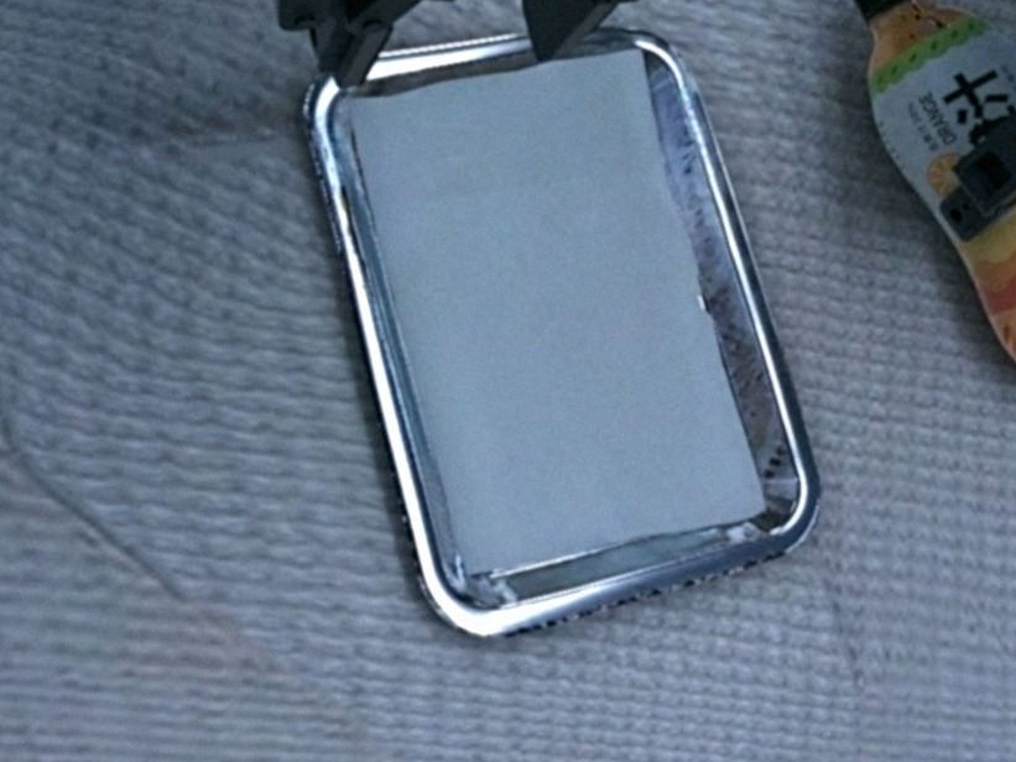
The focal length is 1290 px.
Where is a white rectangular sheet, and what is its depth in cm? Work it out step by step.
Location: (503, 285)
Edges: (492, 74), (615, 542)
Size in pixels = √((615 − 492)² + (542 − 74)²) = 484 px
Real size ≈ 21.7 cm
Distance = focal length × real size / size in pixels = 1290 × 21.7 / 484 = 57.8 cm
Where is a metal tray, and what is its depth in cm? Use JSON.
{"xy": [785, 438], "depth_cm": 57.1}
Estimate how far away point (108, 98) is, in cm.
56.0
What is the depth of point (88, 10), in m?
0.567
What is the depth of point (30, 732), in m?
0.499
